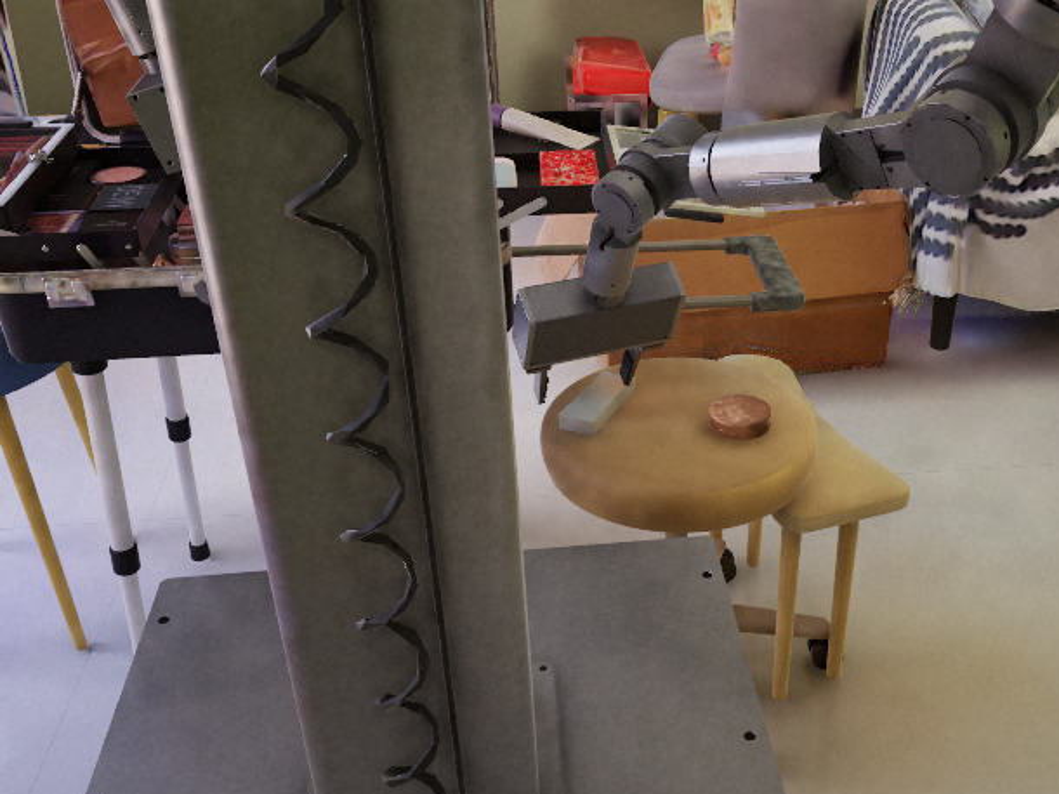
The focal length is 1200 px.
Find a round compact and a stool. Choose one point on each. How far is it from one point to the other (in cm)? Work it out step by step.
Round compact: at (730, 423), depth ≈ 134.2 cm
Stool: at (603, 471), depth ≈ 129.9 cm
Gap across the image ≈ 14.9 cm
Depth gap = 134.2 - 129.9 = 4.3 cm
Distance = √(gap across the image² + depth gap²) = √(14.9² + 4.3²) = 15.5 cm
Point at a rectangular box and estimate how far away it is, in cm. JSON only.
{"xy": [584, 412], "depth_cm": 136.3}
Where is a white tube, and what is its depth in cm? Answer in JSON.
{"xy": [532, 125], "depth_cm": 138.2}
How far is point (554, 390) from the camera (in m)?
2.249
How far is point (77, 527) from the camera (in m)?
1.870
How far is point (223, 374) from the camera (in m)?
2.293
